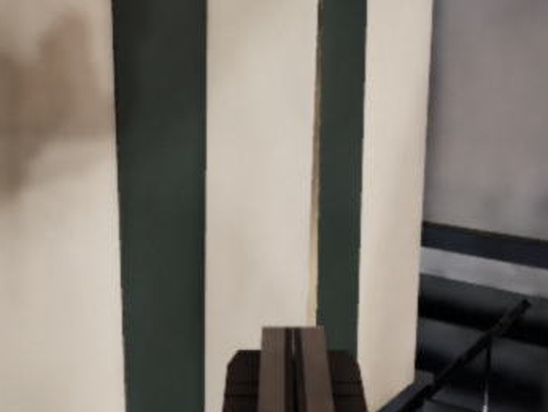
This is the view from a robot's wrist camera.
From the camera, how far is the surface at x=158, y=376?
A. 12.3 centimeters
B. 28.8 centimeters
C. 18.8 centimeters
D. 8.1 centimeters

B. 28.8 centimeters

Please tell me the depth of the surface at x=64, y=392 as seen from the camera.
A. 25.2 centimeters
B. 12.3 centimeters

A. 25.2 centimeters

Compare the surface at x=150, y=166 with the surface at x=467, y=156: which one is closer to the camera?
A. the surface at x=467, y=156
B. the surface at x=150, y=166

B. the surface at x=150, y=166

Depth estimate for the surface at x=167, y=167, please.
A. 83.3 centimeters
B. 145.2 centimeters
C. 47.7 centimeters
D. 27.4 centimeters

D. 27.4 centimeters

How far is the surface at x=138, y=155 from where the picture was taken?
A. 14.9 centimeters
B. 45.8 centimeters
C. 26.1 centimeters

C. 26.1 centimeters

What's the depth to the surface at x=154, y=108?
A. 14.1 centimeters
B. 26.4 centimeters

B. 26.4 centimeters

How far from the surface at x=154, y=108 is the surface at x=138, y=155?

1.7 centimeters

